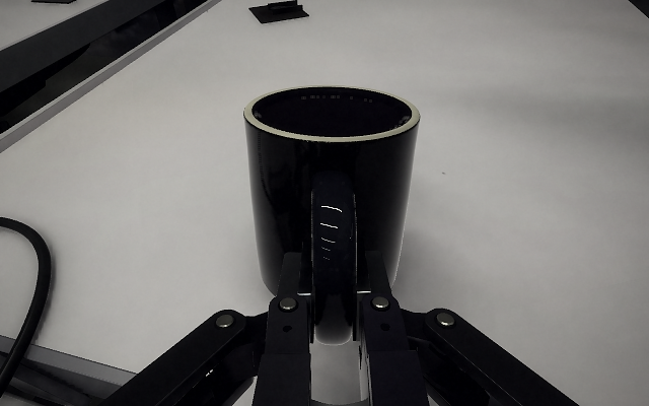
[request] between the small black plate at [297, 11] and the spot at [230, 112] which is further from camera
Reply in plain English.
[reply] The small black plate at [297, 11] is deeper.
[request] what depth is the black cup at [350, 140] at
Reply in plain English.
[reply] 13.6 centimetres.
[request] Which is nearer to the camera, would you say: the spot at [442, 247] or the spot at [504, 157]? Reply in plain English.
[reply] The spot at [442, 247] is closer.
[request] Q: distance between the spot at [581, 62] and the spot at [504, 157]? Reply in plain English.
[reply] Just about 24.6 centimetres.
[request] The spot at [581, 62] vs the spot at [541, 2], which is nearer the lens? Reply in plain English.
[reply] the spot at [581, 62]
